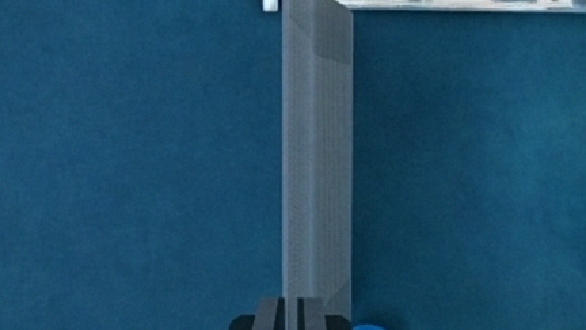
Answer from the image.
Depth of the point at x=518, y=140 from the viewer? No need to be exact. About 59 cm
Please compute the straight-line distance between the point at x=95, y=4 and the point at x=451, y=80. No need to be exact. About 37 cm
Is the separation between the point at x=2, y=105 and the camera under 41 cm? Reply YES or NO. NO
